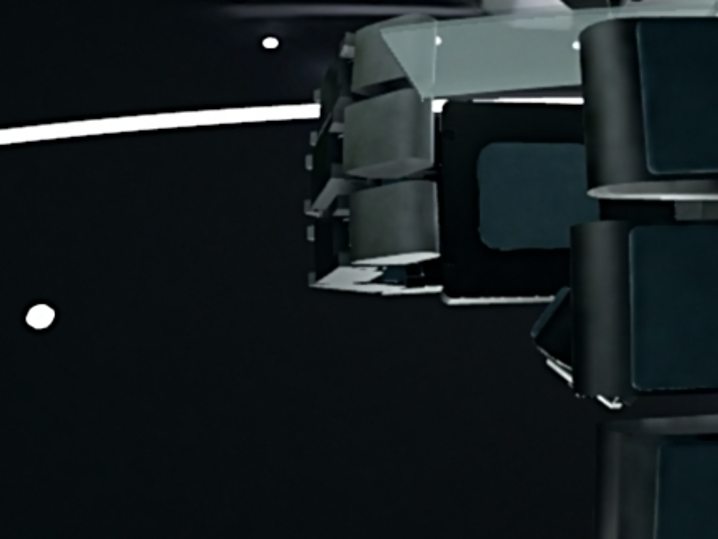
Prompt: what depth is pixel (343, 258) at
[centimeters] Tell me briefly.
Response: Pixel (343, 258) has a depth from the camera of 24.9 centimeters.

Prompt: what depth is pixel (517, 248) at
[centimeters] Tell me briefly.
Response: Pixel (517, 248) has a depth from the camera of 33.1 centimeters.

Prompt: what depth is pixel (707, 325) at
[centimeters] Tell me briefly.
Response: Pixel (707, 325) has a depth from the camera of 8.3 centimeters.

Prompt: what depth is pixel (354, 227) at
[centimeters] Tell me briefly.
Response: Pixel (354, 227) has a depth from the camera of 24.4 centimeters.

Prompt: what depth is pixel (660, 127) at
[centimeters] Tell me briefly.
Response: Pixel (660, 127) has a depth from the camera of 8.4 centimeters.

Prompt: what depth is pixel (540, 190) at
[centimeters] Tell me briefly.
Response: Pixel (540, 190) has a depth from the camera of 33.2 centimeters.

